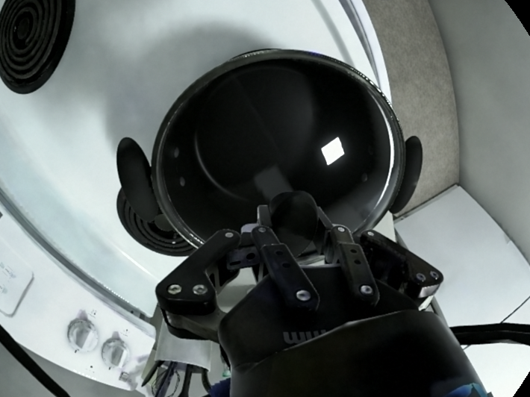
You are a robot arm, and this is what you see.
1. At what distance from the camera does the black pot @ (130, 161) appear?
Close to 7.4 in.
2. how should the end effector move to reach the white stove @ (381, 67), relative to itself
The move is 7.5 in right, 7.0 in up and 7.1 in forward.
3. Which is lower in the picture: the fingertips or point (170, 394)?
Point (170, 394) is lower in the picture.
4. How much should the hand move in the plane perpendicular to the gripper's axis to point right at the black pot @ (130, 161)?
5.5 in left and 1.6 in up, roughly.
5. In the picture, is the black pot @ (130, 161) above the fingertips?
Yes.
